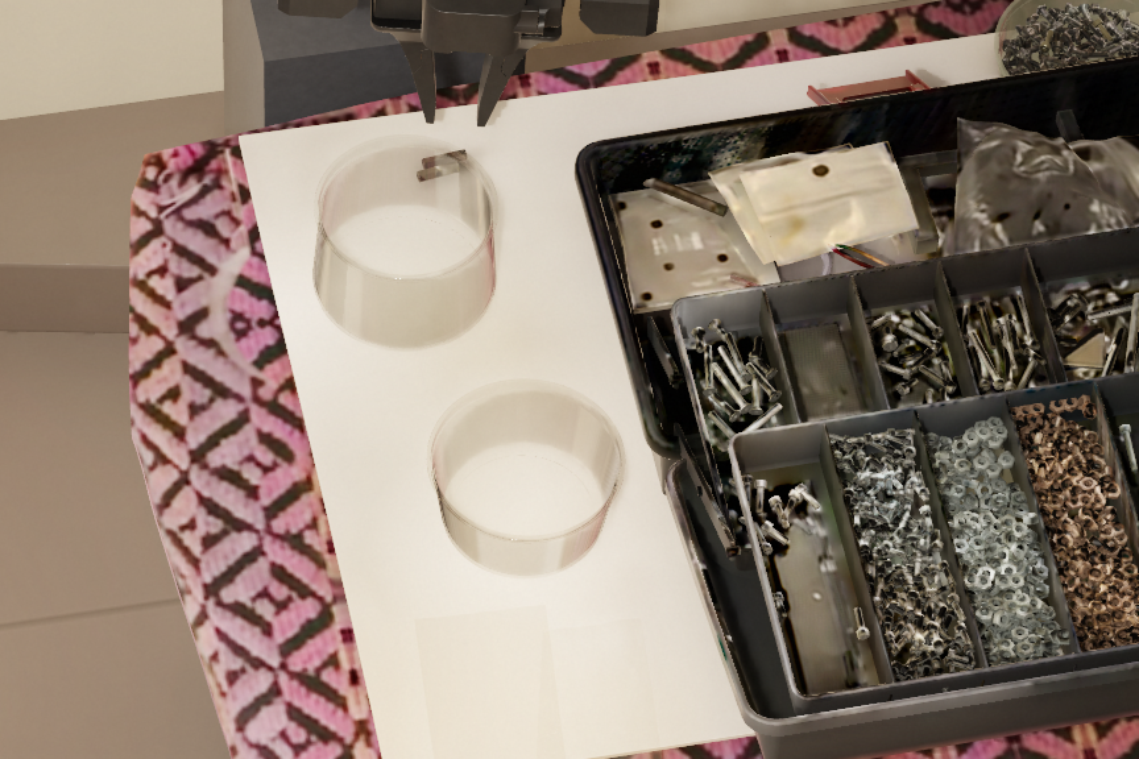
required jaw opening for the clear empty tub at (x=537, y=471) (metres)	0.1
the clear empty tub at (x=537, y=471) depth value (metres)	2.6
